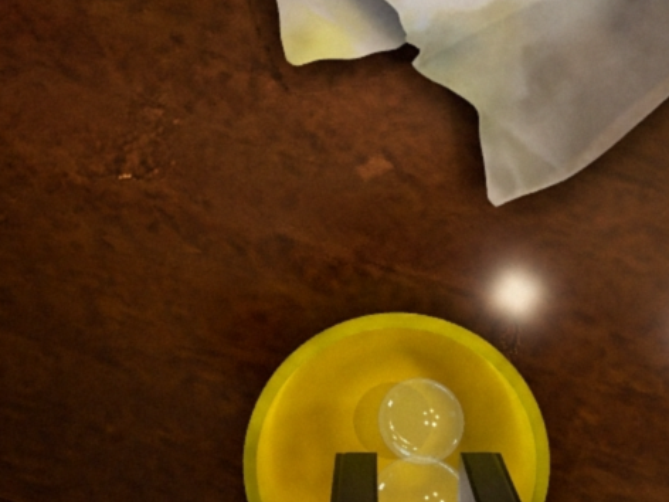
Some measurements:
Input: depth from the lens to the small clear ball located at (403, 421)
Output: 21.2 cm.
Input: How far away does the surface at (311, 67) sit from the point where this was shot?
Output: 21.6 cm.
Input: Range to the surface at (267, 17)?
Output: 21.5 cm.
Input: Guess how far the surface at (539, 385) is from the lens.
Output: 22.1 cm.
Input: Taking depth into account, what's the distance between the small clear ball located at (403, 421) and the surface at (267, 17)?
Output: 9.5 cm.
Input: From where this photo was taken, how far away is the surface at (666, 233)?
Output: 21.7 cm.
